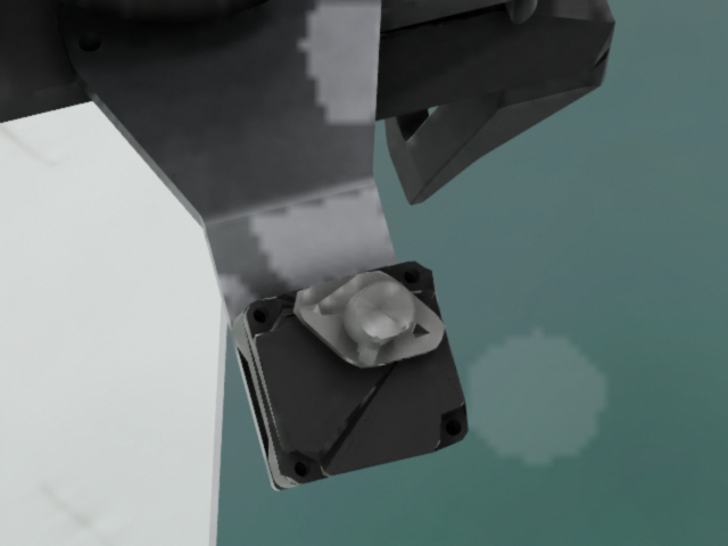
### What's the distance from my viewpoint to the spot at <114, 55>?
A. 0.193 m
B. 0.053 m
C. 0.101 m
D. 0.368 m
D.

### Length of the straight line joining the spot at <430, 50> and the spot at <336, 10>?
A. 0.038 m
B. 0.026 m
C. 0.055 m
B.

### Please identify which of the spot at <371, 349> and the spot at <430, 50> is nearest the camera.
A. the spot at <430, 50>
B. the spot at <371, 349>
B.

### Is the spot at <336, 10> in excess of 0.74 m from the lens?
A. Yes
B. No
B.

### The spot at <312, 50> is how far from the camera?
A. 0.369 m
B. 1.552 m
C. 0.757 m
A.

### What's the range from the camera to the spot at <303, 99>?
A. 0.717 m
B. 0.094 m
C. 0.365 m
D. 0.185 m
C.

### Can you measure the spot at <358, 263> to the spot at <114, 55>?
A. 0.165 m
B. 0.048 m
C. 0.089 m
B.

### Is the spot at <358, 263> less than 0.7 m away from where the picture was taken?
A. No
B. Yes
B.

